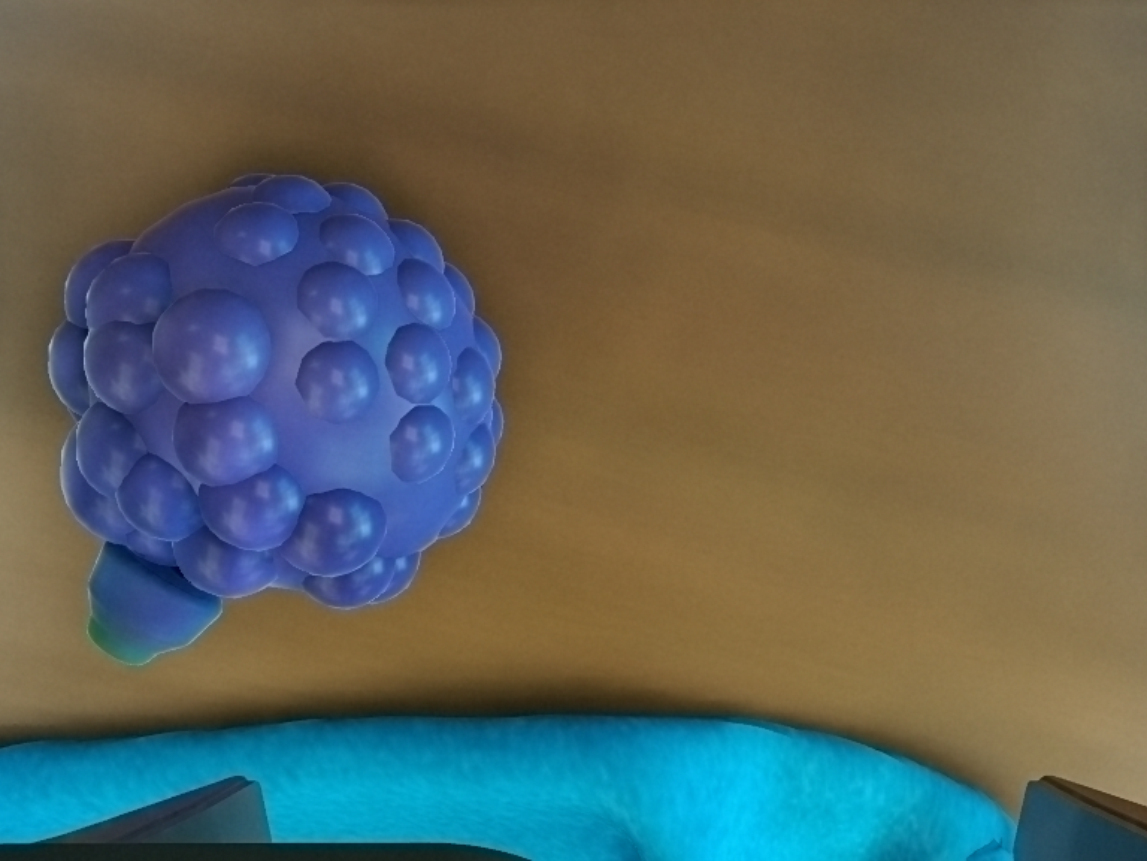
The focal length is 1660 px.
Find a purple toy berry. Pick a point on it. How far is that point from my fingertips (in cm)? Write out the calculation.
Where the fingertips would meet: pixel (644, 812), depth ≈ 16.3 cm
Purple toy berry: pixel (259, 323), depth ≈ 19.1 cm
Forward = object depth − fingertip depth = 19.1 − 16.3 = 2.8 cm
Right of the fingertips ≈ -4.4 cm
Down from the fingertips ≈ -5.0 cm
Straight-line distance = √(forward² + right² + down²) = √(2.8² + (-4.4)² + (-5.0)²) = 7.2 cm
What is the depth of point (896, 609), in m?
0.26
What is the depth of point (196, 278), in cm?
19.4
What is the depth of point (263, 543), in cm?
19.7
